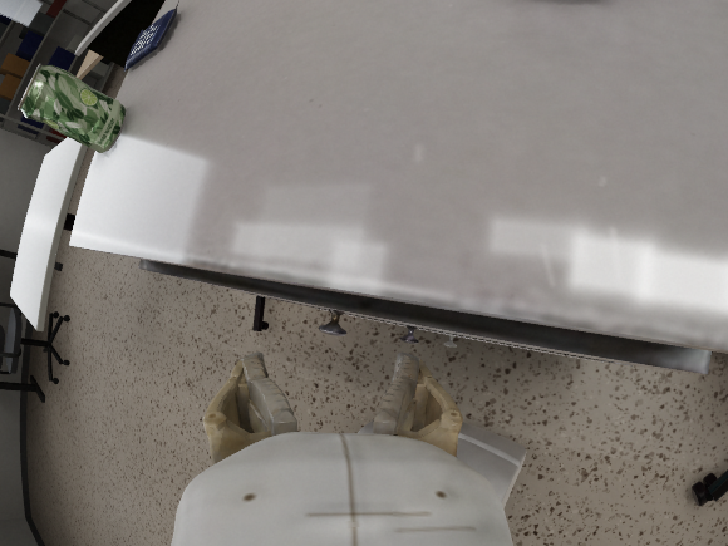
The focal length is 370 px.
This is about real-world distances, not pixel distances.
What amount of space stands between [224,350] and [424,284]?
139.0 centimetres

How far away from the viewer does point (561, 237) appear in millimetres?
119

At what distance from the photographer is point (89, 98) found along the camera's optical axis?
28.1 cm

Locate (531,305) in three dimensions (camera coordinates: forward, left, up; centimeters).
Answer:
(12.0, -5.8, -1.1)

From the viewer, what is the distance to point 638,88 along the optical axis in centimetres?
11.1

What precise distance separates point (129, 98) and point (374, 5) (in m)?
0.325

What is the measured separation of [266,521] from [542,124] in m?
0.155

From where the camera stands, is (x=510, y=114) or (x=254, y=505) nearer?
(x=254, y=505)

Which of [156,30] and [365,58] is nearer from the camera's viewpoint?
[365,58]

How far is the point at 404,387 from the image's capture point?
0.516 ft

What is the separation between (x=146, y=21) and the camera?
83.6 centimetres

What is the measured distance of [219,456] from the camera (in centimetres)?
10.6

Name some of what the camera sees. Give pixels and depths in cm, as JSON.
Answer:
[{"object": "green drink can", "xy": [60, 103], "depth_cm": 25.3}, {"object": "dark blue snack bar", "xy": [146, 37], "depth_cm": 34.4}]

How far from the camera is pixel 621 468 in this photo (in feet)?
2.269

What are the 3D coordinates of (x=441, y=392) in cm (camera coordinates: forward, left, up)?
(15.3, -3.4, -5.1)

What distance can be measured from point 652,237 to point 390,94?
0.128 meters

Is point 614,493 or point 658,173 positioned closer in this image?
point 658,173

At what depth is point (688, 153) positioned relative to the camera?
0.099m
